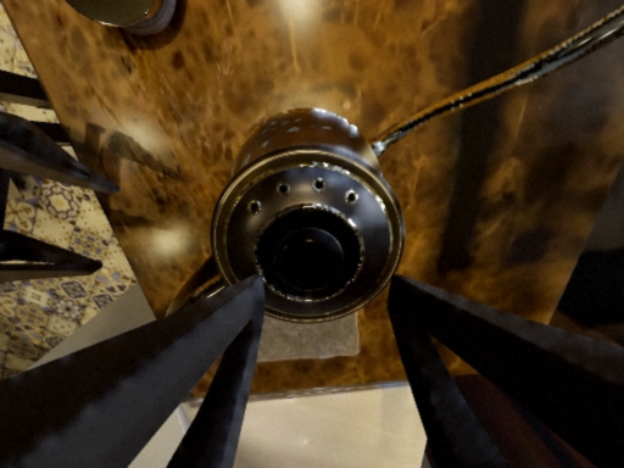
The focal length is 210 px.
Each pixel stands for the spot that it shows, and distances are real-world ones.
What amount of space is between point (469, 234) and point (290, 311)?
29.2cm

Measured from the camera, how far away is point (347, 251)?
3.90 inches

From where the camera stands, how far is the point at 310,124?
5.65 inches

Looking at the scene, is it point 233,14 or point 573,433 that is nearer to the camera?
point 573,433

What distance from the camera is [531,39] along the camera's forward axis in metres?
0.206

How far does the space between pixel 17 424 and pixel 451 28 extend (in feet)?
1.061

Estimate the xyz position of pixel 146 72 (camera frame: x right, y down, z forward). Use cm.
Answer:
(-16.5, -16.1, 20.7)

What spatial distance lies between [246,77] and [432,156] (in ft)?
0.727

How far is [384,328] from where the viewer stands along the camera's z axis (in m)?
0.347

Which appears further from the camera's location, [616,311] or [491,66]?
[616,311]

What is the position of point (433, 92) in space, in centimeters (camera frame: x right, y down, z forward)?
(12.9, -15.1, 22.0)

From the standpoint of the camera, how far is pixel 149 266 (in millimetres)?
290

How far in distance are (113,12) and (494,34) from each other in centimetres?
33.5

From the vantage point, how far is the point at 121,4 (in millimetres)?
158

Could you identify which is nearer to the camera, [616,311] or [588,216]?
[588,216]

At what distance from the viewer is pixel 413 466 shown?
0.838m

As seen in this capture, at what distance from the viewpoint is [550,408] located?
2.5cm
